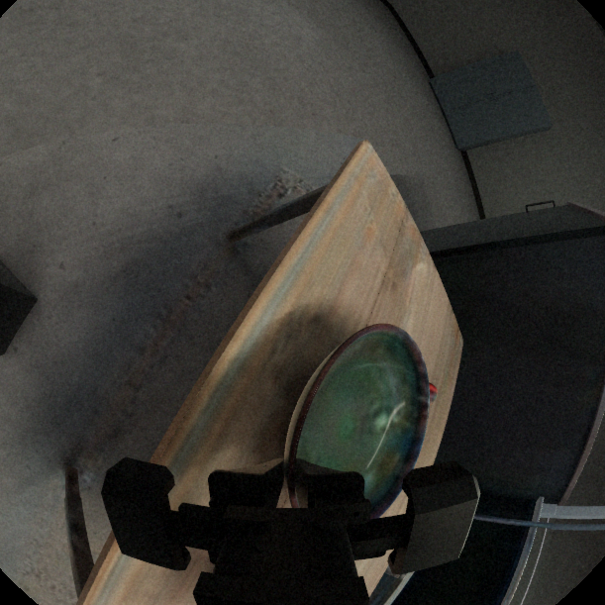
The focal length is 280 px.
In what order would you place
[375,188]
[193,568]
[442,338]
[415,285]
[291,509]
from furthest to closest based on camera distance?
[442,338] → [415,285] → [375,188] → [193,568] → [291,509]

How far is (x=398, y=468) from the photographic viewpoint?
272 millimetres

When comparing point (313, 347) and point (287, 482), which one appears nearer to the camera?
point (287, 482)

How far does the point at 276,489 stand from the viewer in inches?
5.78

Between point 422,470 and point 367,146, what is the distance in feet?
1.413

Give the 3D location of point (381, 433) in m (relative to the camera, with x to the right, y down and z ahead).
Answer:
(0.091, 0.150, 0.288)

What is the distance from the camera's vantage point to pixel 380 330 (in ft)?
0.770

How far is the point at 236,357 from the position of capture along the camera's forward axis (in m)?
0.212

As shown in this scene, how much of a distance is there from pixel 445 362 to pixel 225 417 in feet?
1.725

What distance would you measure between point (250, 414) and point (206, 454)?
5.0 centimetres

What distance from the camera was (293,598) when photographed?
4.5 centimetres

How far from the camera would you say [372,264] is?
359 millimetres

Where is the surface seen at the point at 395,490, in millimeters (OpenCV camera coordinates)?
(105, 211, 252)

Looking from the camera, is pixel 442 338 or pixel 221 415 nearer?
pixel 221 415

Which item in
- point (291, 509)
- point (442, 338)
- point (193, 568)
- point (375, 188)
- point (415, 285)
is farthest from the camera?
point (442, 338)

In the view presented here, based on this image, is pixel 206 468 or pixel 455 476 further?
pixel 206 468

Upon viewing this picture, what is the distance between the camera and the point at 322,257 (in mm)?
289

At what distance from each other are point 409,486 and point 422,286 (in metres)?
0.429

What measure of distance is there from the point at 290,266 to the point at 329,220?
0.084 metres

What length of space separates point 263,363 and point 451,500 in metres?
0.175

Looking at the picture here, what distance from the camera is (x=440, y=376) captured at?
0.536m

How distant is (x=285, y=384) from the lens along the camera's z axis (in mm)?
245

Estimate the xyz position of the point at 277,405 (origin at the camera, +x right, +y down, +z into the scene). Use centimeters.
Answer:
(-2.2, 9.2, 23.7)
